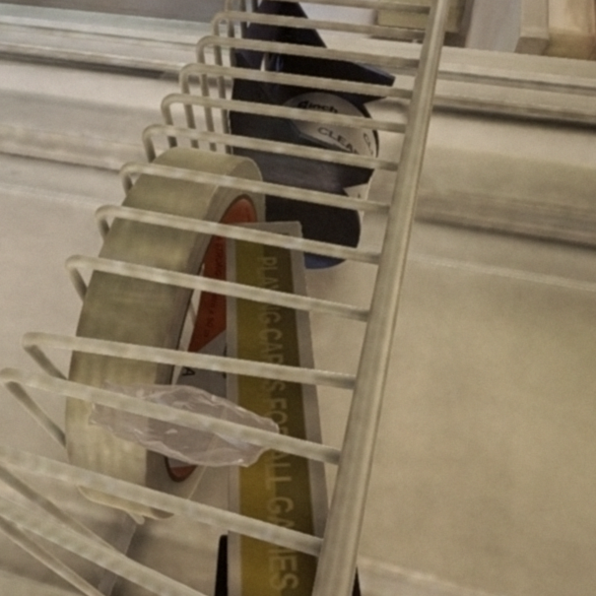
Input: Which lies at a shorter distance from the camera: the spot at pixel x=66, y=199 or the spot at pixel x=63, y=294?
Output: The spot at pixel x=63, y=294
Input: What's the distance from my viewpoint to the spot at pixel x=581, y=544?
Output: 19.3cm
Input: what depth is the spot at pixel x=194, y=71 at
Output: 14.4cm
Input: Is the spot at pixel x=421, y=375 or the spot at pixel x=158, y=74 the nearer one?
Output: The spot at pixel x=421, y=375
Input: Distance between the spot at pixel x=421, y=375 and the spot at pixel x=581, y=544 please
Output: 7.7cm
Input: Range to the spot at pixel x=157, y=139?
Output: 31.0cm
